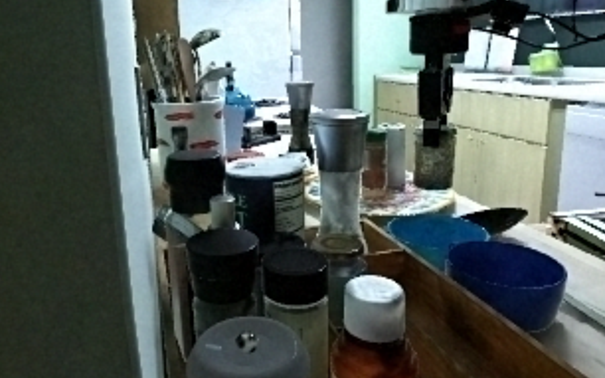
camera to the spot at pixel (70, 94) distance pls Around 124 millimetres
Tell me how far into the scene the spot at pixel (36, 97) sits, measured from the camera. Around 122 millimetres
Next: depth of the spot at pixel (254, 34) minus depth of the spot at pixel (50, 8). Around 2197 millimetres
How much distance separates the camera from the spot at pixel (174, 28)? Around 975 millimetres
